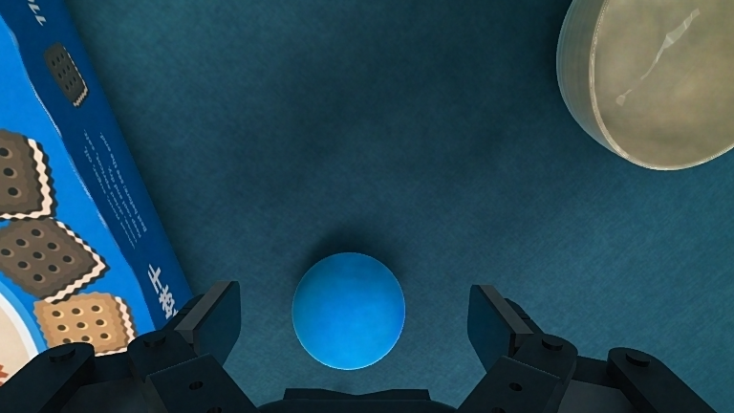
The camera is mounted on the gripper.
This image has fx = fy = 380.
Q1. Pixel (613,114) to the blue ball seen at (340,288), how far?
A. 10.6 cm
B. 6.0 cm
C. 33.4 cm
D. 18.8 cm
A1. D.

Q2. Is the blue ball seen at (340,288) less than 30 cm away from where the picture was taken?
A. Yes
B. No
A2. A.

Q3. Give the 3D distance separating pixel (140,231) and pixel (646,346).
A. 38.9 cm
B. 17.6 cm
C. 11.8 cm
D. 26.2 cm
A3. A.

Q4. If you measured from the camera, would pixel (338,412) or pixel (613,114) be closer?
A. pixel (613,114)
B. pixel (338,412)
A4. B.

